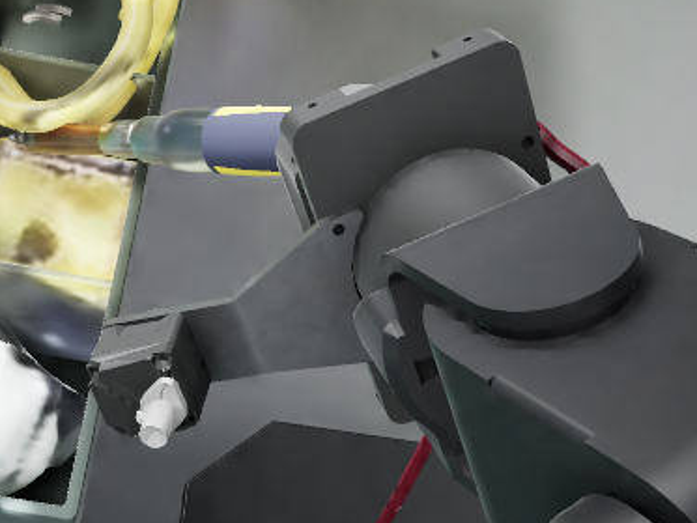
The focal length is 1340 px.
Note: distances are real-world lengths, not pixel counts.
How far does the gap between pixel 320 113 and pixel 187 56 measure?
1.206 metres

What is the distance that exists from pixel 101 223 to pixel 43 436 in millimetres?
97

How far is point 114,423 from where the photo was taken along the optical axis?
0.360 m

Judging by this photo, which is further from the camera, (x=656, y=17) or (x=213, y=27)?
(x=656, y=17)

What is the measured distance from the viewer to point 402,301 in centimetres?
31.9

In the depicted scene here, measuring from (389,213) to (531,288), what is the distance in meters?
0.079

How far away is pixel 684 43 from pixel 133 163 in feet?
4.122

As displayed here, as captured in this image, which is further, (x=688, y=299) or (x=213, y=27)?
(x=213, y=27)

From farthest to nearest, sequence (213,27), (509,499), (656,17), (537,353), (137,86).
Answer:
(656,17) > (213,27) > (137,86) > (509,499) > (537,353)

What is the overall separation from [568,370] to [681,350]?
0.070ft

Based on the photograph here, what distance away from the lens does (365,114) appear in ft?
1.150

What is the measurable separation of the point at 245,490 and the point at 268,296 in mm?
666

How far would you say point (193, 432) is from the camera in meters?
1.292

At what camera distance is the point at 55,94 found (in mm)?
541

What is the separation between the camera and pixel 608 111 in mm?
1603

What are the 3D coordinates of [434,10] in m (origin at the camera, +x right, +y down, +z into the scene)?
(0.103, -0.303, 1.633)

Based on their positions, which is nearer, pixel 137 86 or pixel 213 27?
pixel 137 86

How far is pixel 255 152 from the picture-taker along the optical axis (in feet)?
1.490

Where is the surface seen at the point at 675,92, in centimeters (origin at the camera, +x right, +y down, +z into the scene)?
(38.9, -20.2, 163.7)

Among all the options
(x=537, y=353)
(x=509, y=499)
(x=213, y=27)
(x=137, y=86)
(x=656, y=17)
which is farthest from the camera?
(x=656, y=17)

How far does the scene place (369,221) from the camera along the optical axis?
14.11 inches

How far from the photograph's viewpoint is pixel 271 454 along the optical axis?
102.3 cm

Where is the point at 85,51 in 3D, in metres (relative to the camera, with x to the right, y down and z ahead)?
(-0.121, -0.097, 0.609)
